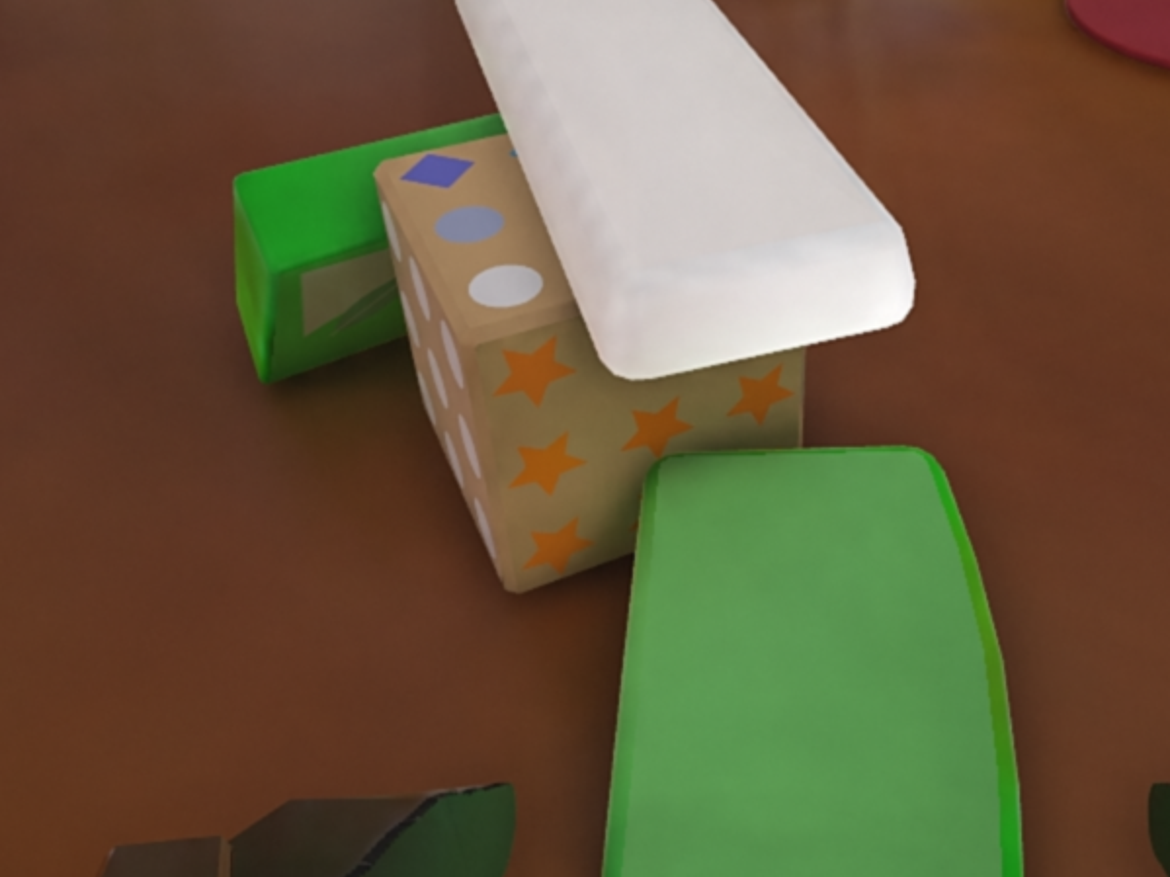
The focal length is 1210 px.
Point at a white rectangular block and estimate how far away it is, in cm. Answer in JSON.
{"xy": [672, 278], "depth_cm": 14.8}
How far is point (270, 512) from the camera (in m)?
0.21
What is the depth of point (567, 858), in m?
0.16
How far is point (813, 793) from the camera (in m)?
0.14
